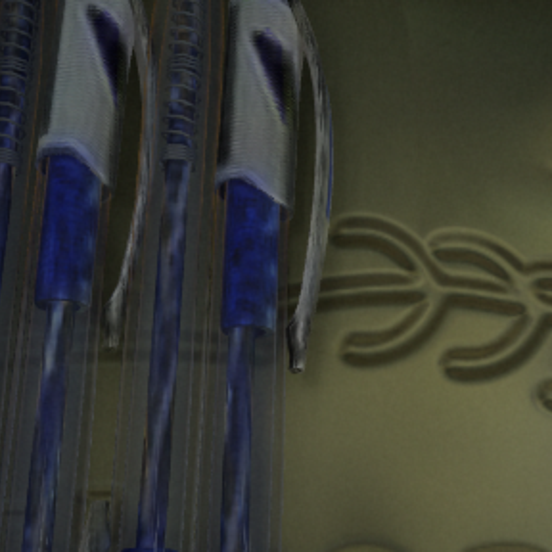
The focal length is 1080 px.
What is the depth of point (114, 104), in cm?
13.5
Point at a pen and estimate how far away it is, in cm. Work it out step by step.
Location: (242, 207)
Edge pixels: (210, 273), (319, 280)
Apparent size = √((319 − 210)² + (280 − 273)²) = 109 px
Real size ≈ 1.3 cm
Depth = focal length × real size / apparent size = 1080 × 1.3 / 109 = 12.9 cm
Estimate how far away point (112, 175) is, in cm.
13.3
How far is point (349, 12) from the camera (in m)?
0.148
